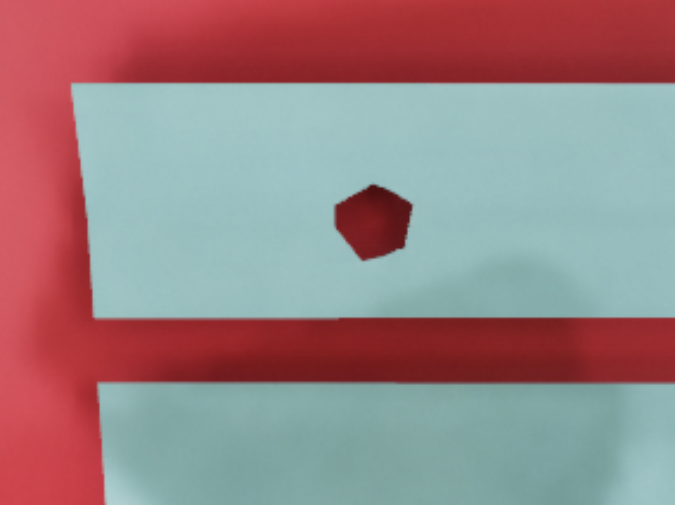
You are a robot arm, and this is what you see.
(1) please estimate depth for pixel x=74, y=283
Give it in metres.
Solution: Roughly 0.122 m from the viewpoint.
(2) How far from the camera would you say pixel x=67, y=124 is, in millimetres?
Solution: Estimated at 118 mm.
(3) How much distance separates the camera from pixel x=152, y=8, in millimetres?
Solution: Around 114 mm.
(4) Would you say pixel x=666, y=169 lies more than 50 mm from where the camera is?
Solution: Yes
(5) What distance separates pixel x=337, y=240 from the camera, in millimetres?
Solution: I'd say 118 mm.
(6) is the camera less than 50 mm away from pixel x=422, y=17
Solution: No
